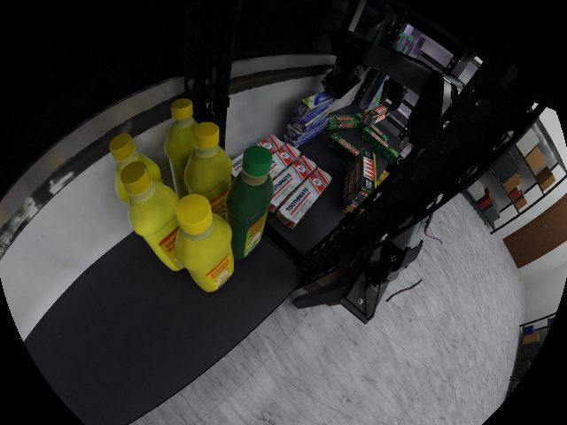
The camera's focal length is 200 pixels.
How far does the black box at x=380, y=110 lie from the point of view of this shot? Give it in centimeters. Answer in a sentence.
The range from the camera to the black box at x=380, y=110 is 56.7 cm.
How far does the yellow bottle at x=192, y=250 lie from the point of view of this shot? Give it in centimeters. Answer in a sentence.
The range from the camera to the yellow bottle at x=192, y=250 is 18.6 cm.
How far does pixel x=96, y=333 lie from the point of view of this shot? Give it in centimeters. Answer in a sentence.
The range from the camera to pixel x=96, y=333 is 23.8 cm.
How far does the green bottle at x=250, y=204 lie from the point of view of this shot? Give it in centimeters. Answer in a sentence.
The range from the camera to the green bottle at x=250, y=204 is 24.3 cm.
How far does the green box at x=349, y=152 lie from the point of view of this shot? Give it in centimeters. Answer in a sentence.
The range from the camera to the green box at x=349, y=152 is 62.9 cm.
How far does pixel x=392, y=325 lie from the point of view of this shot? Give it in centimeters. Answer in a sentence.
The range from the camera to pixel x=392, y=325 is 109.1 cm.
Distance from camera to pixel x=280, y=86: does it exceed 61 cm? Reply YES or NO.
NO
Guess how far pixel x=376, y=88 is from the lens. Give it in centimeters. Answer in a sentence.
From where the picture was taken, pixel x=376, y=88 is about 89.9 cm away.
